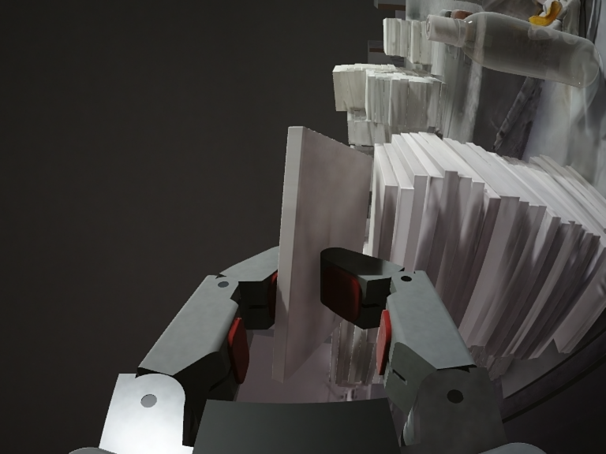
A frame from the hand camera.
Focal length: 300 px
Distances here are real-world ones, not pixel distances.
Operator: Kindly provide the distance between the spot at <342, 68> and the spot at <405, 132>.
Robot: About 361 millimeters, straight-line.
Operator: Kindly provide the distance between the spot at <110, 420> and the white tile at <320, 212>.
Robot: About 152 millimeters, straight-line.
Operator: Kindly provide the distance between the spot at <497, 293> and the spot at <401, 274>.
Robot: About 120 millimeters, straight-line.
